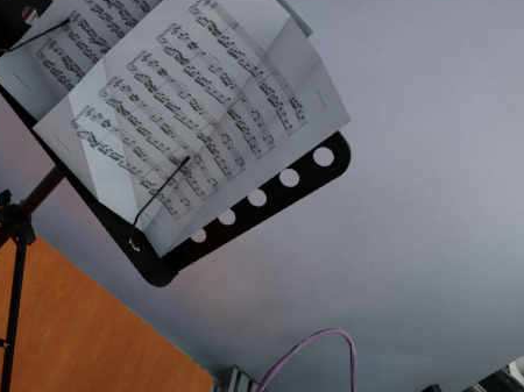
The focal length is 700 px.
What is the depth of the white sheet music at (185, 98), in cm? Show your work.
True span: about 20.0 cm
Edges: (127, 34), (263, 183)
Span in the image = sqrt((263 - 127)^2 + (183 - 34)^2) = 202 px
Depth = focal length * true span / span in the image = 700 * 20.0 / 202 = 69.3 cm
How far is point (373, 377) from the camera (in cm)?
132.5
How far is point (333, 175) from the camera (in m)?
0.696
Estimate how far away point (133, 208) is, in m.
0.781
